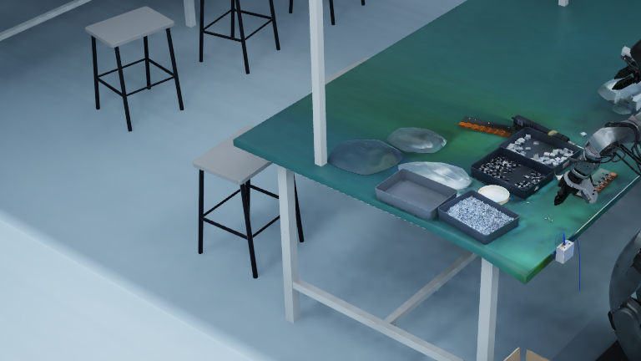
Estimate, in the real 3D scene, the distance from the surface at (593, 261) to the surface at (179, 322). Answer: I get 162 centimetres.
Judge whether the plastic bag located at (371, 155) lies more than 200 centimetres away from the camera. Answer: yes
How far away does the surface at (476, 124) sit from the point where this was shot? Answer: Depth: 428 centimetres.
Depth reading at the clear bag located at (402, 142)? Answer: 418 centimetres.
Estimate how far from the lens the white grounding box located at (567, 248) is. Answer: Approximately 365 centimetres.
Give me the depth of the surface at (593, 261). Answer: Depth: 484 centimetres.
